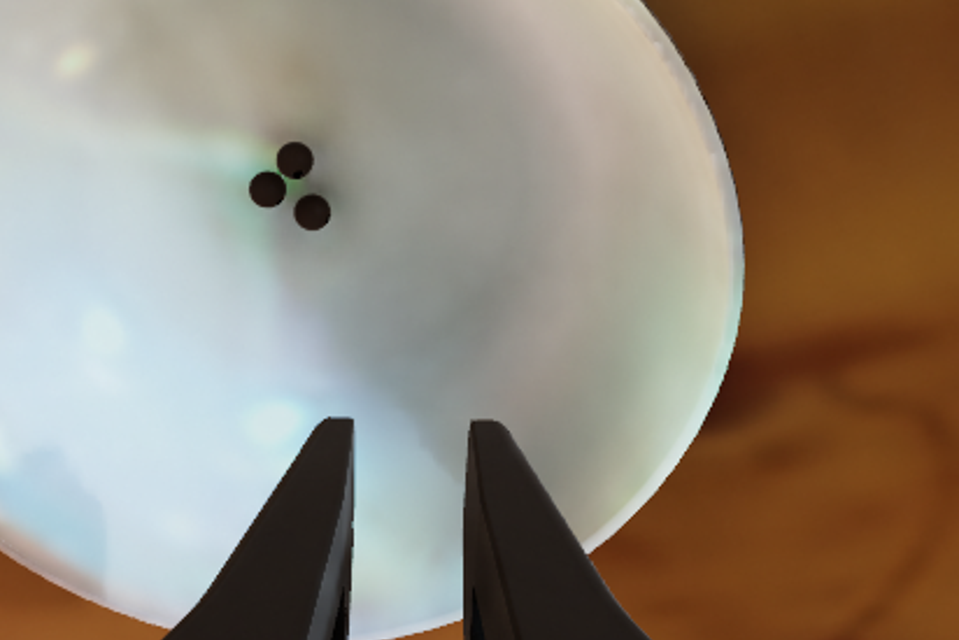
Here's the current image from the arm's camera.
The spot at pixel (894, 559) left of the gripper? No.
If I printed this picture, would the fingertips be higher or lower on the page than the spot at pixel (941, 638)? Higher.
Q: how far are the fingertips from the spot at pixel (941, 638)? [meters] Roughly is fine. 0.15 m.
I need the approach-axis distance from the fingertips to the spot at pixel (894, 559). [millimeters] 58 mm.
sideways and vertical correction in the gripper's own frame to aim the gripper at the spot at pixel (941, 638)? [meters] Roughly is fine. Right 0.09 m; down 0.10 m.
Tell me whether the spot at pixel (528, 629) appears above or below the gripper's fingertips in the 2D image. Below.
